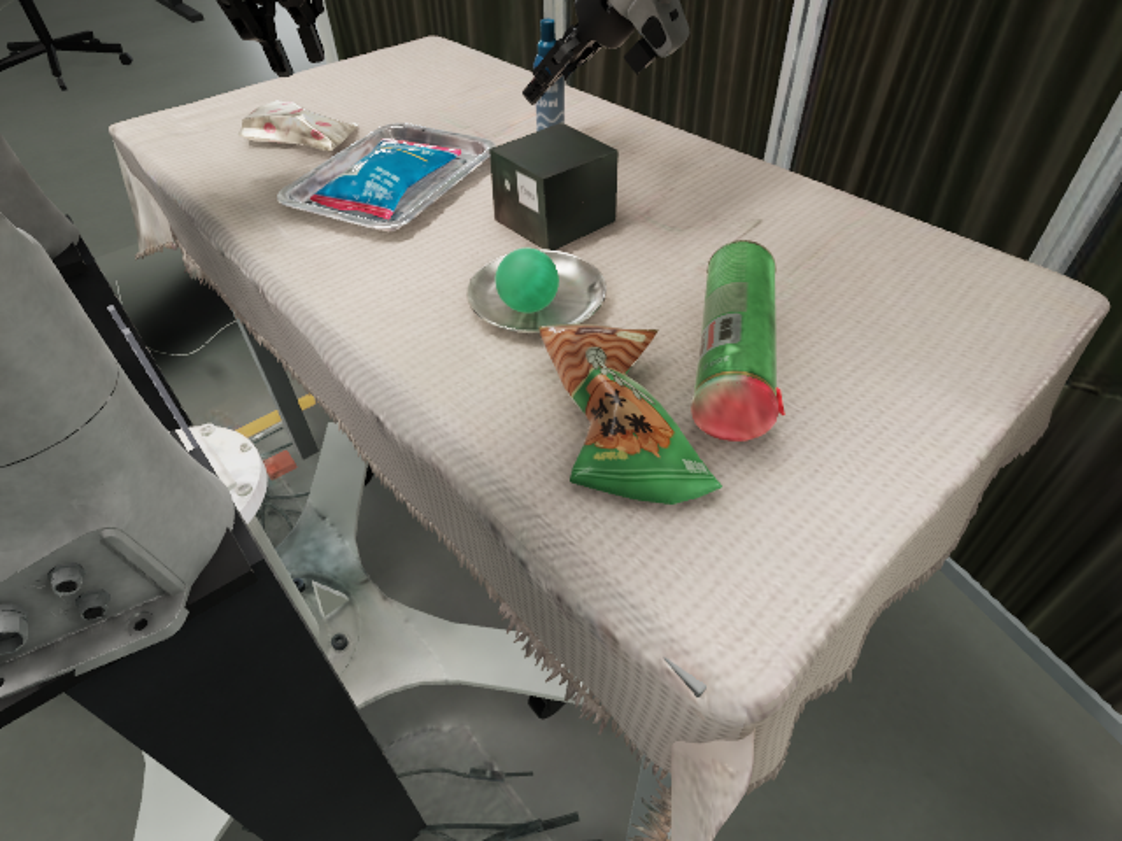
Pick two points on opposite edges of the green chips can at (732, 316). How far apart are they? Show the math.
Physical size ≈ 6.2 cm
Edge pixels: (703, 315), (776, 318)
Apparent size = sqrt((776 - 703)^2 + (318 - 315)^2) = 73 px
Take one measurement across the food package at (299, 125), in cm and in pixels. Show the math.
Physical size ≈ 14.4 cm
Edge pixels: (245, 117), (350, 133)
Apparent size = sqrt((350 - 245)^2 + (133 - 117)^2) = 106 px
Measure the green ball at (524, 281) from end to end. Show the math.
Physical size ≈ 6.0 cm
Edge pixels: (504, 302), (549, 257)
Apparent size = sqrt((549 - 504)^2 + (302 - 257)^2) = 64 px
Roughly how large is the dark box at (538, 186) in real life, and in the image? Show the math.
Physical size ≈ 14.1 cm
Edge pixels: (492, 190), (616, 182)
Apparent size = sqrt((616 - 492)^2 + (190 - 182)^2) = 124 px
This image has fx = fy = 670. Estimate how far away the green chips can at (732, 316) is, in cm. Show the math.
Depth = focal length * physical size / apparent size = 670 * 6.2 / 73 = 56.9 cm
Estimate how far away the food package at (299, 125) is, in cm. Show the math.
Depth = focal length * physical size / apparent size = 670 * 14.4 / 106 = 91.0 cm
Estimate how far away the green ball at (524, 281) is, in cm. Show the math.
Depth = focal length * physical size / apparent size = 670 * 6.0 / 64 = 62.8 cm
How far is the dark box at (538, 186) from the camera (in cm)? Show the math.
Depth = focal length * physical size / apparent size = 670 * 14.1 / 124 = 76.2 cm
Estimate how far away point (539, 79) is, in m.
0.830
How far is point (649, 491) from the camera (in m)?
0.497
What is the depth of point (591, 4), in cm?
77.5
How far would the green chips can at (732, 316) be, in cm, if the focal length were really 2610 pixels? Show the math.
Depth = focal length * physical size / apparent size = 2610 * 6.2 / 73 = 221.7 cm
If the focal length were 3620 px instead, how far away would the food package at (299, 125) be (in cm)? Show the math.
Depth = focal length * physical size / apparent size = 3620 * 14.4 / 106 = 491.8 cm
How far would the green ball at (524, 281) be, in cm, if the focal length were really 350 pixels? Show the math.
Depth = focal length * physical size / apparent size = 350 * 6.0 / 64 = 32.8 cm
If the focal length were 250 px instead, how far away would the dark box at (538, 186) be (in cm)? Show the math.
Depth = focal length * physical size / apparent size = 250 * 14.1 / 124 = 28.4 cm
